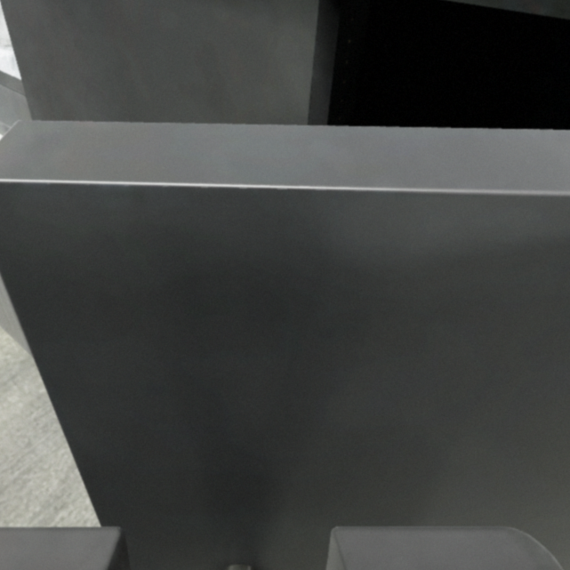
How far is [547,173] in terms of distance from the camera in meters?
0.071

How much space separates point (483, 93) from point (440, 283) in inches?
31.26

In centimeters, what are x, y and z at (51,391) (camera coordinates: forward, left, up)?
(9.4, 4.5, -2.0)

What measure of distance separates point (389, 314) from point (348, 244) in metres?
0.016

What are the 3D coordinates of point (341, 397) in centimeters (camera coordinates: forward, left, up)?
(9.6, -1.0, -2.1)

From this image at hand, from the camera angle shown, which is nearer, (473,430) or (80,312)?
(80,312)

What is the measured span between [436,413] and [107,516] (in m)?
0.087

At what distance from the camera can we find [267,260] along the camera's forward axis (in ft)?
0.241

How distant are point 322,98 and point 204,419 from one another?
0.208 metres

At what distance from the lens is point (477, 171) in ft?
0.233

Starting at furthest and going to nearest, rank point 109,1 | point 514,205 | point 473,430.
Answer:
point 109,1
point 473,430
point 514,205

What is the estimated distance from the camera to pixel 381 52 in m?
0.826

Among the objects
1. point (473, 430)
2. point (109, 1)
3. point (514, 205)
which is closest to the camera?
point (514, 205)

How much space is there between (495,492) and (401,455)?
0.027 metres

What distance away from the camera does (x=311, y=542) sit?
0.453ft

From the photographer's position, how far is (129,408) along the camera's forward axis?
98 millimetres

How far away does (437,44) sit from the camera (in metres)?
0.770

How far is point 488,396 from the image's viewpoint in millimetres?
96

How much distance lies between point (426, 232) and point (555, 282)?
2.2cm

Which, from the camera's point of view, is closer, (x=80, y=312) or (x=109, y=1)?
(x=80, y=312)

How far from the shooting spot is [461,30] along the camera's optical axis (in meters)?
0.740

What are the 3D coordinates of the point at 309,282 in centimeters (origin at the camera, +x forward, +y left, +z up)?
(7.7, -0.3, 0.1)

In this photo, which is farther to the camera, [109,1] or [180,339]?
[109,1]
